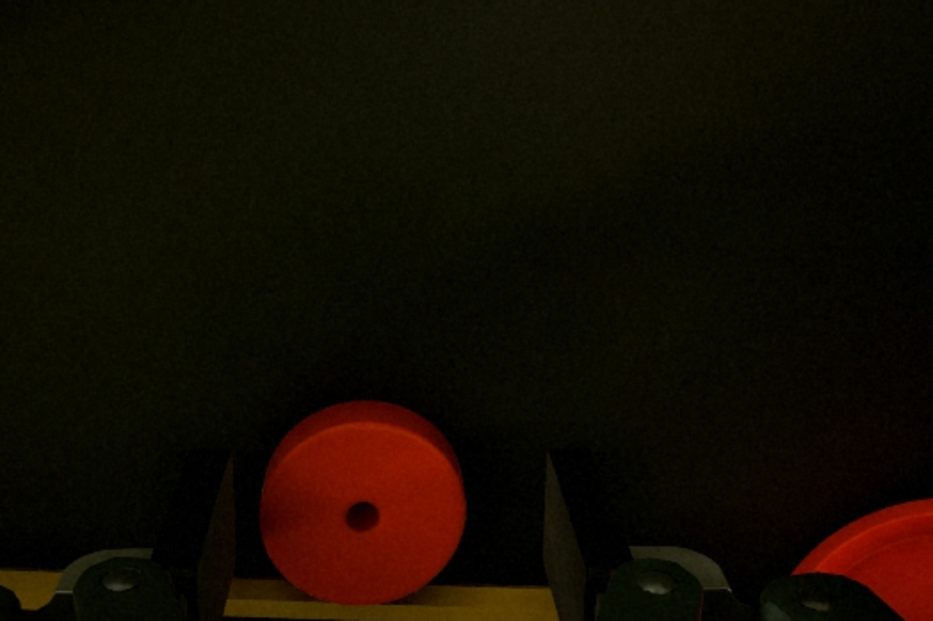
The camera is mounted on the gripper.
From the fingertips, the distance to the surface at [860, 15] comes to 10.5 cm.
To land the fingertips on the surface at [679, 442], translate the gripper 5.0 cm to the right, 0.4 cm up and 1.2 cm forward.
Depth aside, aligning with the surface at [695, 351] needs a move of 5.2 cm to the right and 2.1 cm up.
